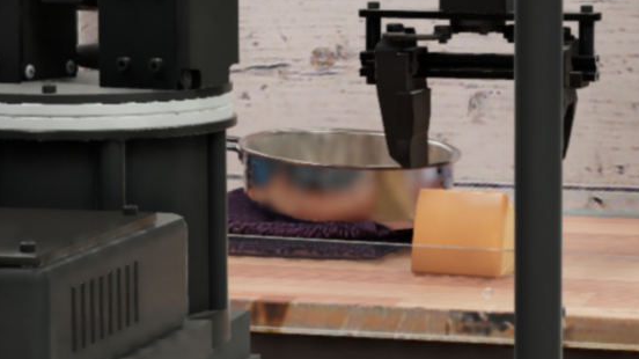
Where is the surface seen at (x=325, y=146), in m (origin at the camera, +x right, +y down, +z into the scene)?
(0.003, -0.015, 1.215)

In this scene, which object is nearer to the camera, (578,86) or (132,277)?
(132,277)

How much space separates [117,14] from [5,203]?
68 millimetres

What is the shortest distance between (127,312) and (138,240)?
0.022 meters

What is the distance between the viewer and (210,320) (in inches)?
32.18

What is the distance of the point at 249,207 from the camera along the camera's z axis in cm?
117.5

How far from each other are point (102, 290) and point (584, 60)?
1.250 ft

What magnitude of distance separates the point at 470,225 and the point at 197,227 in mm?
274

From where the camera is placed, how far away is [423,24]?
1260mm

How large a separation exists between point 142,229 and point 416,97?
13.04 inches

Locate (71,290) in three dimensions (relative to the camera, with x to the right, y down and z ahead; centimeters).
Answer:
(-6.7, 3.0, 71.1)

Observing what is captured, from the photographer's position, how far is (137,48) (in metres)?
0.812

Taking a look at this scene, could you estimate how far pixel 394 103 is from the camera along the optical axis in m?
1.085

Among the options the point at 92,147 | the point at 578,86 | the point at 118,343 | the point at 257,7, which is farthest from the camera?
the point at 257,7

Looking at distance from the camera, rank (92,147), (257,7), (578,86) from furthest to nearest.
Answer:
(257,7) > (578,86) > (92,147)

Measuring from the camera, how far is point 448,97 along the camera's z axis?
49.63 inches

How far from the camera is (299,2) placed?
1.277 metres

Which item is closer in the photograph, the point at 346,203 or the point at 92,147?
the point at 92,147

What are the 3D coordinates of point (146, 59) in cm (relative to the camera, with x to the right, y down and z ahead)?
(-5.4, -3.7, 81.0)

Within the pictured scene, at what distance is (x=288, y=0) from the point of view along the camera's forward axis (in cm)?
127.9

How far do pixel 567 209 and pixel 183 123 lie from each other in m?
0.469

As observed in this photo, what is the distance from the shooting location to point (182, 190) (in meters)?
0.818

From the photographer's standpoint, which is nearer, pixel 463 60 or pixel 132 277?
pixel 132 277
